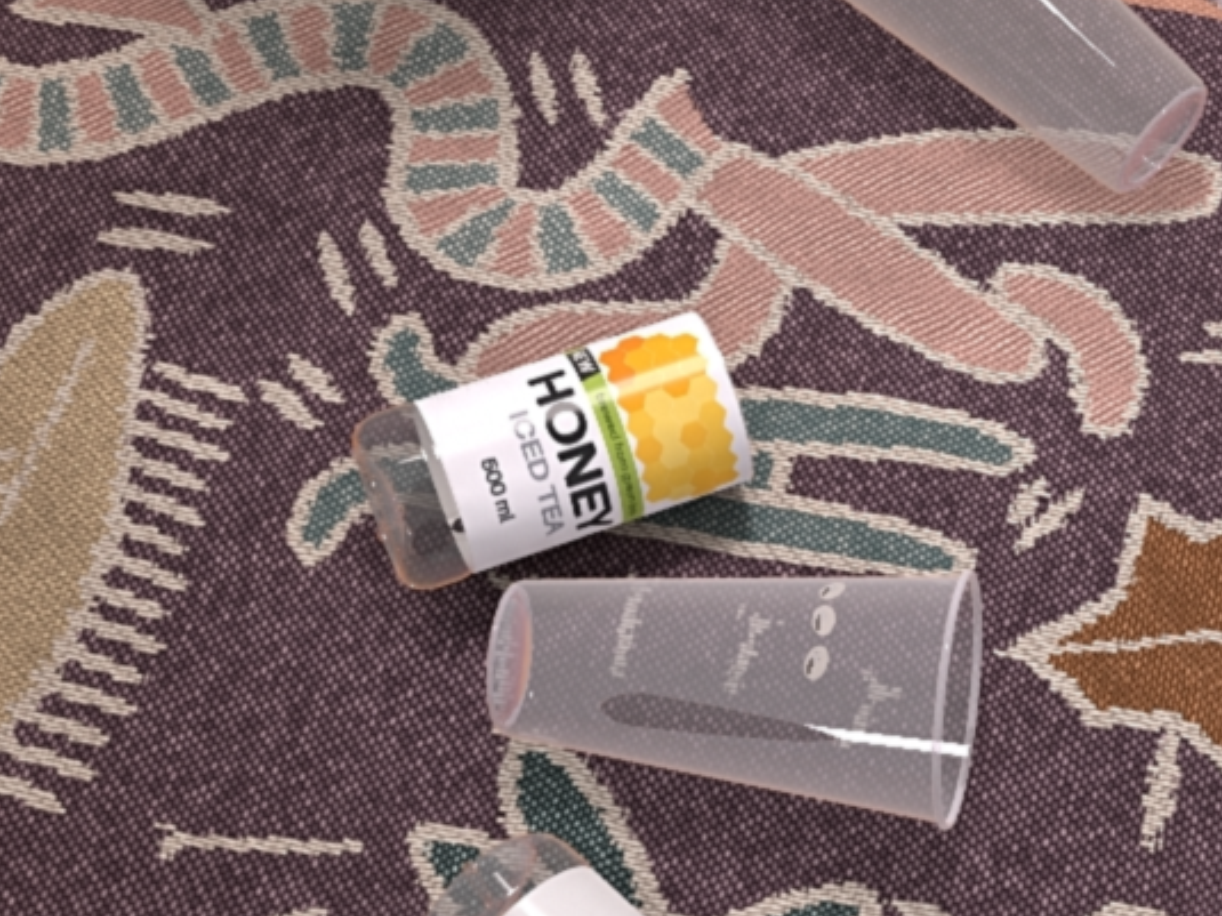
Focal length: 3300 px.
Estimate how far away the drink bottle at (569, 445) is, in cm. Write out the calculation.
Real size ≈ 11.9 cm
Endpoints: (372, 511), (735, 390)
Apparent size = √((735 - 372)² + (511 - 390)²) = 383 px
Distance = focal length · real size / apparent size = 3300 · 11.9 / 383 = 102.5 cm
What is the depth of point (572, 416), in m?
1.031
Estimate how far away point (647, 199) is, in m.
1.140
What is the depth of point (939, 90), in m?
1.171
